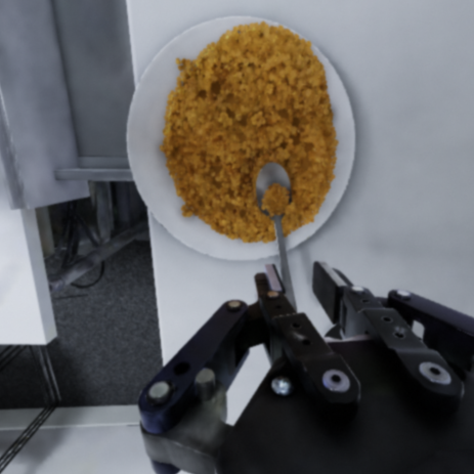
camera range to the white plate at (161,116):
214 millimetres
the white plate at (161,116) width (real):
187 millimetres
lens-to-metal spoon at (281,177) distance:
227 millimetres
